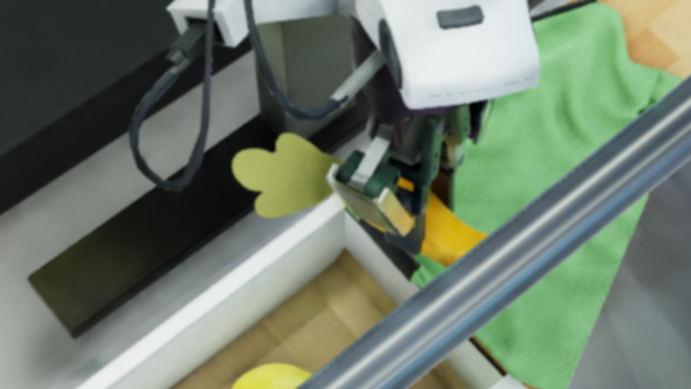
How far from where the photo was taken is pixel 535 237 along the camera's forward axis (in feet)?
1.864

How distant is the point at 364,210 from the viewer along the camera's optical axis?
0.960m

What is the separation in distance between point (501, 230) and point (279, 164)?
19.60 inches

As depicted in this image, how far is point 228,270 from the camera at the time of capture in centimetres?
174.9

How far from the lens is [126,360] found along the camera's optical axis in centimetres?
110.6

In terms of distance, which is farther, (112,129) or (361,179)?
(112,129)

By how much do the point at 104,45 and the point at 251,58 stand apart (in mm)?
171

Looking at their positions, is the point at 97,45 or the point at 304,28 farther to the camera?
the point at 97,45

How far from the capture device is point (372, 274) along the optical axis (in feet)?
3.901

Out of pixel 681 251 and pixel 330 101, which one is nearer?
pixel 681 251

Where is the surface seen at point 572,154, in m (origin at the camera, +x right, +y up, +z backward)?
(0.138, 0.024, -1.142)

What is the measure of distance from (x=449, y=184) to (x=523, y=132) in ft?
0.473

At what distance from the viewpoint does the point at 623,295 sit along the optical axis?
877 millimetres

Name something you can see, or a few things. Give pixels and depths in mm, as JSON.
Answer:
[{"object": "orange yellow vegetable", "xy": [305, 177], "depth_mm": 1060}]

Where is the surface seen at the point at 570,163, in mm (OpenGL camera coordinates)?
(136, 19, -1140)

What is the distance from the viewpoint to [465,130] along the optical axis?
39.03 inches

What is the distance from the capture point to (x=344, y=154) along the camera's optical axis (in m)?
1.803

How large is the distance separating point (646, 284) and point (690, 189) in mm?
104
